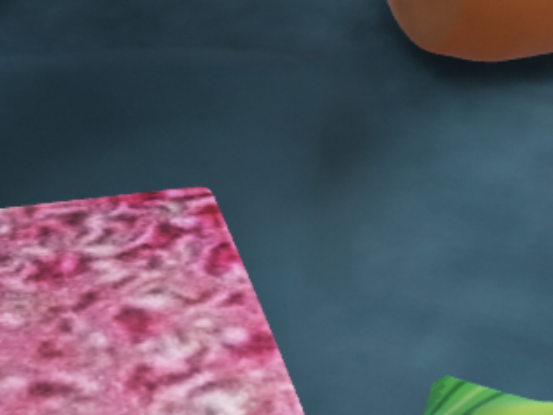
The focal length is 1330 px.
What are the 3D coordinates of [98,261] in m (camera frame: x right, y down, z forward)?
(-0.036, 0.011, 0.269)

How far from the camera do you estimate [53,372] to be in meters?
0.239

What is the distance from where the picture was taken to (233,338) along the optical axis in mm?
249

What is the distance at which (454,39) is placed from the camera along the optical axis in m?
0.334

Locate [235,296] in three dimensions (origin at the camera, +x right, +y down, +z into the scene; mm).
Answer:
(-8, 18, 260)

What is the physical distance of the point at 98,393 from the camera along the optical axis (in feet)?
0.772

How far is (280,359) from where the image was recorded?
0.245m

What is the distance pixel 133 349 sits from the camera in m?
0.246

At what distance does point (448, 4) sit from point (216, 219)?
3.49 inches

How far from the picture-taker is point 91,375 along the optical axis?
9.41 inches

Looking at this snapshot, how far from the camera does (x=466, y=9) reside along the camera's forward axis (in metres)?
0.324
